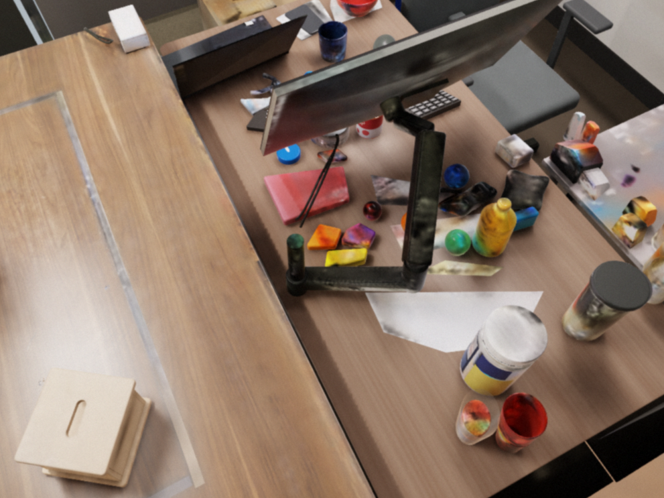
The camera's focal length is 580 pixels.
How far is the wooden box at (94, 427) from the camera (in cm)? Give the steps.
Real size: about 18.4 cm
Edges: (33, 409), (139, 441)
Size in the image = sqrt((139 - 33)^2 + (441 - 409)^2) = 111 px
Depth = focal length * real size / size in the image = 580 * 18.4 / 111 = 96.1 cm
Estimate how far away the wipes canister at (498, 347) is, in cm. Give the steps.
Real size: about 10.5 cm
Edges: (480, 329), (523, 372)
Size in the image = sqrt((523 - 480)^2 + (372 - 329)^2) = 61 px
Depth = focal length * real size / size in the image = 580 * 10.5 / 61 = 99.8 cm
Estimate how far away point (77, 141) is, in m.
1.420
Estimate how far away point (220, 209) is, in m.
1.292
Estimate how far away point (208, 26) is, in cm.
199.6
